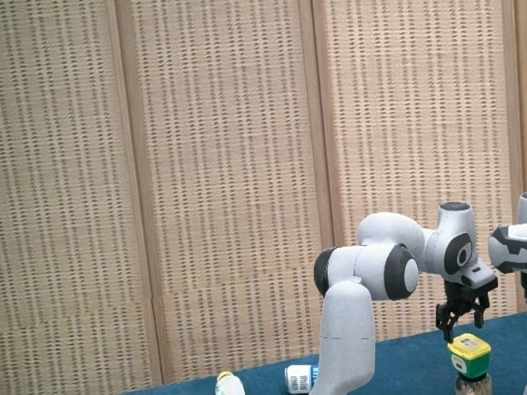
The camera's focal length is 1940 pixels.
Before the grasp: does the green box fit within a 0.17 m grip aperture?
yes
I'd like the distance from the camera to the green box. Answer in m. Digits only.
4.44
